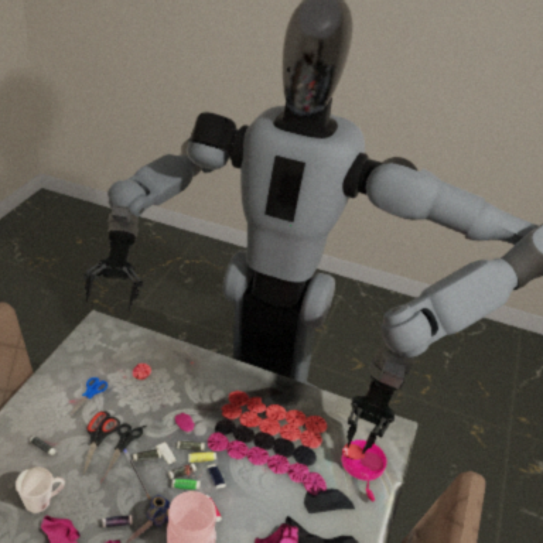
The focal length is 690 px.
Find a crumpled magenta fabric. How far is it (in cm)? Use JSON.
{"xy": [58, 526], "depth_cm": 137.3}
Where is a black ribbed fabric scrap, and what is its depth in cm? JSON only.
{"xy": [342, 502], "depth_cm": 146.0}
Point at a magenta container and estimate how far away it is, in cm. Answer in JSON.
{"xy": [358, 467], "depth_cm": 153.8}
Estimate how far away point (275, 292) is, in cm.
175.5
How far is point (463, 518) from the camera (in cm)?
124.1
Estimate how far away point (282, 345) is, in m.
1.873
